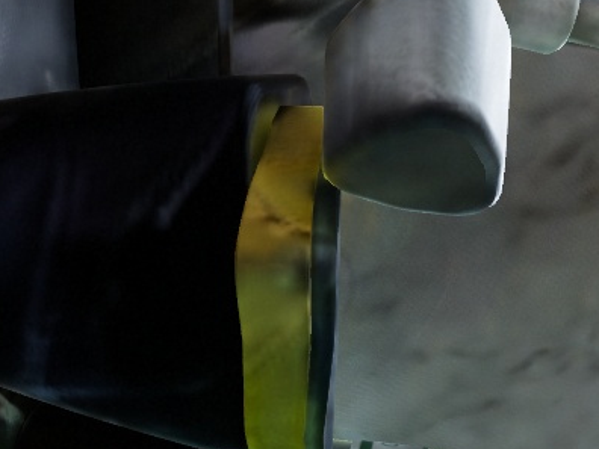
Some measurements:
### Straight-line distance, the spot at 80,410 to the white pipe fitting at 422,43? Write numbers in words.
Sixteen centimetres.

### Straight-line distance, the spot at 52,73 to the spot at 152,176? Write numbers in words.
Twelve centimetres.

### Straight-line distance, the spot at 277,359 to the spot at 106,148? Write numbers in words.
Seven centimetres.

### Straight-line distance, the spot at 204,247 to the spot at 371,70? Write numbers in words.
Seven centimetres.

